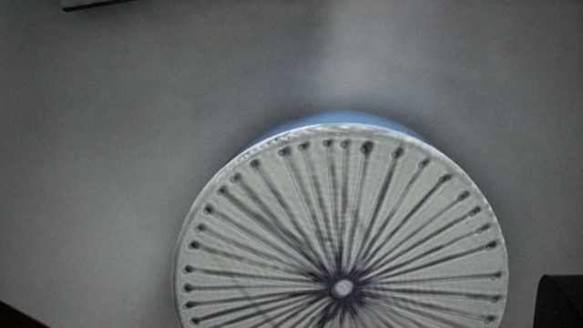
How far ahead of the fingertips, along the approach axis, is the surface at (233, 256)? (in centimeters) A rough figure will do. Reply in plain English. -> Ignoring sideways offset, the surface at (233, 256) is ahead of the fingertips along the approach axis by 9 centimeters.
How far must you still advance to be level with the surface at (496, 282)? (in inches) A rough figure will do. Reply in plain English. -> To be level with the surface at (496, 282), the gripper must still advance 4 inches.
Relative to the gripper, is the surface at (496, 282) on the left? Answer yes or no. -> No.
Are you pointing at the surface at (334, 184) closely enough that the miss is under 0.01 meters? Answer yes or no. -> No.
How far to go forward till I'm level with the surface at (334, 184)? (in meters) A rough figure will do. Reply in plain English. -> Projected onto the approach axis, the distance from the fingertips to the surface at (334, 184) comes to 0.09 meters.
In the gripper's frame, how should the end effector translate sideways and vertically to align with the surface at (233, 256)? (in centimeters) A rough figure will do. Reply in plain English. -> The sideways and vertical offset from the gripper's axis to the surface at (233, 256) is 1 centimeter left and 4 centimeters down.
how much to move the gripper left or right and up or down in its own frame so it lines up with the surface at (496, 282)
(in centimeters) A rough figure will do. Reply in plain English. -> In the gripper's frame, pointing the fingers straight at the surface at (496, 282) calls for a shift of 7 centimeters right and 5 centimeters down.
